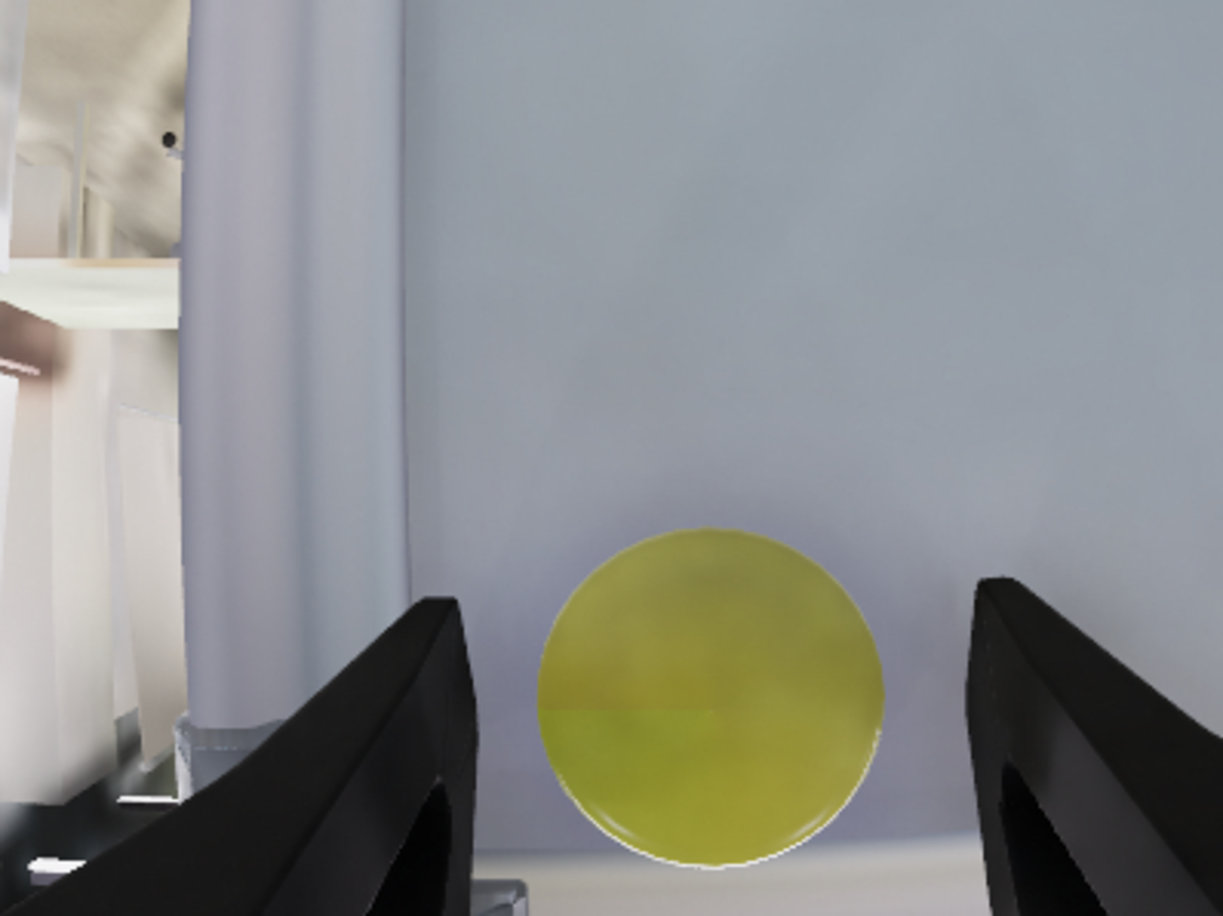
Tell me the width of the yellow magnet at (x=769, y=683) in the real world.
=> 2.7 cm.
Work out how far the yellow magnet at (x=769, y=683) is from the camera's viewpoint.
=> 10.8 cm.
